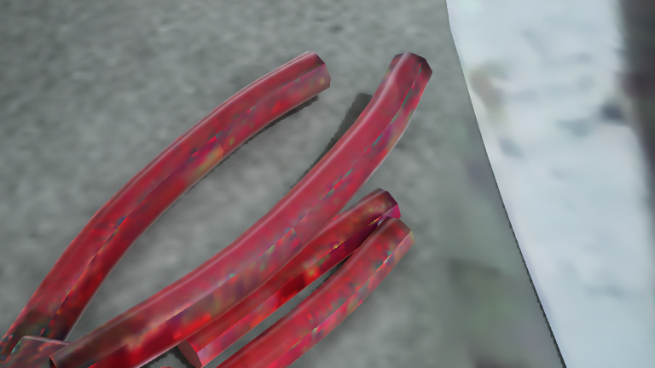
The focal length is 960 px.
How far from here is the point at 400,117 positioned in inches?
10.22

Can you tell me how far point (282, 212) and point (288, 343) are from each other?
0.03 meters

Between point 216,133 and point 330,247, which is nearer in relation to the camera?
point 330,247

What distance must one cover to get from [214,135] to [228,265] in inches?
2.13

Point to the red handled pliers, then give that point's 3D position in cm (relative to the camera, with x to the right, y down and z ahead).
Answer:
(150, 331), at (-4.0, 3.4, 21.7)

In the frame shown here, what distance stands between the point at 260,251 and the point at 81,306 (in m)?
0.05

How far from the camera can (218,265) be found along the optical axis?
8.90 inches

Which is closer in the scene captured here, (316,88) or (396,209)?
(396,209)

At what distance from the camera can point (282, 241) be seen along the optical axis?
23.2cm

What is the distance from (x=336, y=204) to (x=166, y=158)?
0.05 meters

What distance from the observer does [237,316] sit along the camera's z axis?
0.764 feet

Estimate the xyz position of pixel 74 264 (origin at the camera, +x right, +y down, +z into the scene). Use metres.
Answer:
(-0.063, 0.020, 0.239)

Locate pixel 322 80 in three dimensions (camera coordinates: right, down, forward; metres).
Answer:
(-0.001, -0.031, 0.286)

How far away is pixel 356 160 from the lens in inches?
9.73

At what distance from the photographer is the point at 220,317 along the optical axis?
0.23 meters

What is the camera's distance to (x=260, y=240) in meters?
0.23

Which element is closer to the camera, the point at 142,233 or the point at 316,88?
the point at 142,233

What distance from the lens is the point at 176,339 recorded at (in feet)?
0.73
